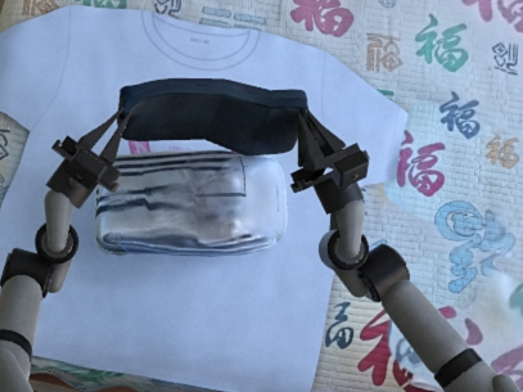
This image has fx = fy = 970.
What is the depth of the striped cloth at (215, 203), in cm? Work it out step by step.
True size ≈ 30.0 cm
Opposite edges: (95, 203), (286, 203)
Size in pixels = 286 − 95 = 191 px
Distance from the camera = focal length × true size ÷ size in pixels = 970 × 30.0 ÷ 191 = 152.4 cm
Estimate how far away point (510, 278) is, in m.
1.64
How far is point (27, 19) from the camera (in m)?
1.68
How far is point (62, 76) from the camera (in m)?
1.65
